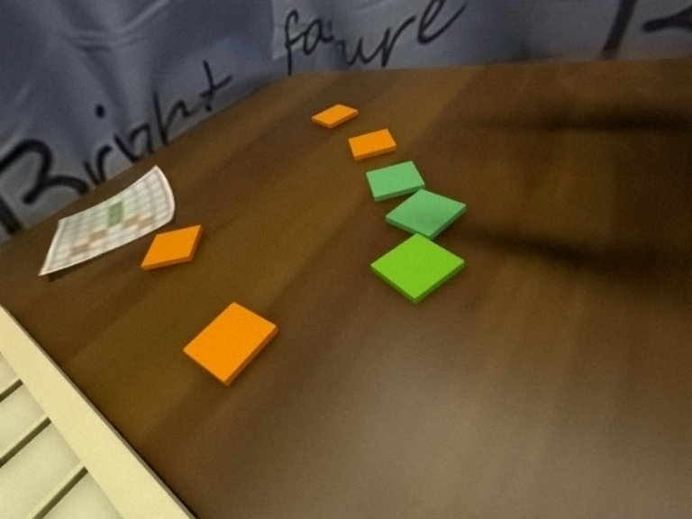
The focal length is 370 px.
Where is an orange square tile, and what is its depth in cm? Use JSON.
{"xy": [375, 144], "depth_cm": 22.5}
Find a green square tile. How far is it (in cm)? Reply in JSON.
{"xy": [396, 184], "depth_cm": 18.8}
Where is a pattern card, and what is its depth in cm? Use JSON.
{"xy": [114, 220], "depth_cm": 23.2}
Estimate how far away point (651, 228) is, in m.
0.14
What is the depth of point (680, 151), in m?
0.17
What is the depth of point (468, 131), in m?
0.22
